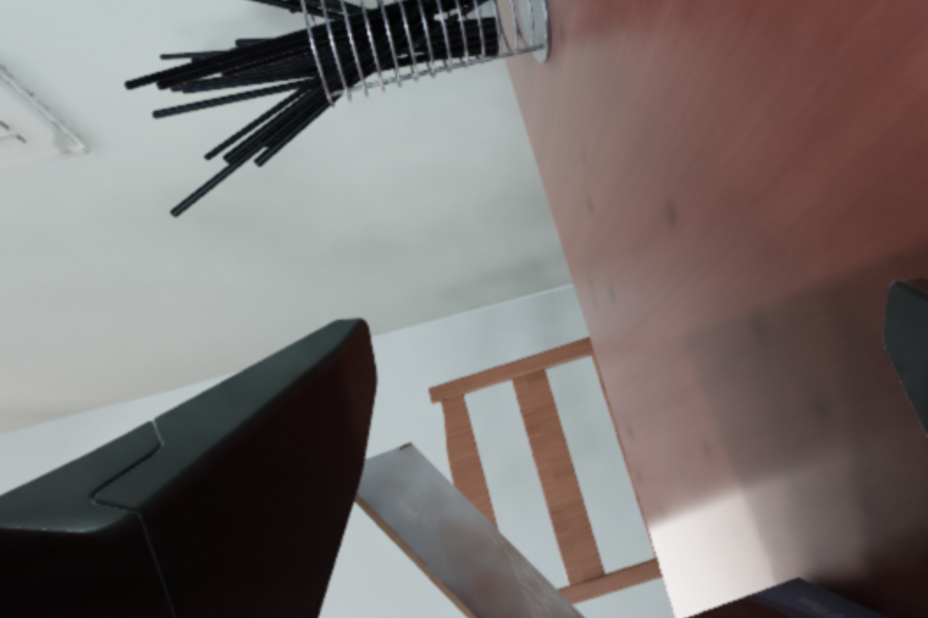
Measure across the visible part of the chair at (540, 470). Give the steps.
True size ≈ 40.4 cm
Opposite edges: (507, 363), (580, 601)
Size in pixels = √((580 − 507)² + (601 − 363)²) = 249 px
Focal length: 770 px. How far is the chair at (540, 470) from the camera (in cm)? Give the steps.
Distance from the camera = focal length × true size ÷ size in pixels = 770 × 40.4 ÷ 249 = 124.9 cm
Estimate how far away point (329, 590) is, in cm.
169.7
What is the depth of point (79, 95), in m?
0.69
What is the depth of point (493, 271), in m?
1.64
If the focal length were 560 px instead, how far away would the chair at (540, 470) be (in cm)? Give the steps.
Distance from the camera = focal length × true size ÷ size in pixels = 560 × 40.4 ÷ 249 = 90.9 cm
